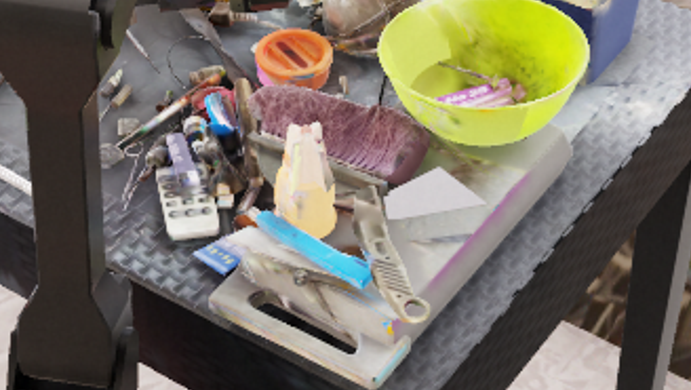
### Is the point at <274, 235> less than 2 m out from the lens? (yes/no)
yes

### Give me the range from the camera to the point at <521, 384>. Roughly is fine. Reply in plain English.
I'd say 2.2 m.

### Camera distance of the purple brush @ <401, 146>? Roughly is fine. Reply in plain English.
About 1.4 m.

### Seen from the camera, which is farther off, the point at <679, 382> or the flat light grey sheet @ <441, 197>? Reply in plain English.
The point at <679, 382>, I'd say.

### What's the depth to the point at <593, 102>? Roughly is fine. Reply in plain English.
Maybe 1.6 m.

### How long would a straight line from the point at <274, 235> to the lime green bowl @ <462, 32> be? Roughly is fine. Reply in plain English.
Looks like 0.3 m.

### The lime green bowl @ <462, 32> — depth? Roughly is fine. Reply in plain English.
I'd say 1.5 m.

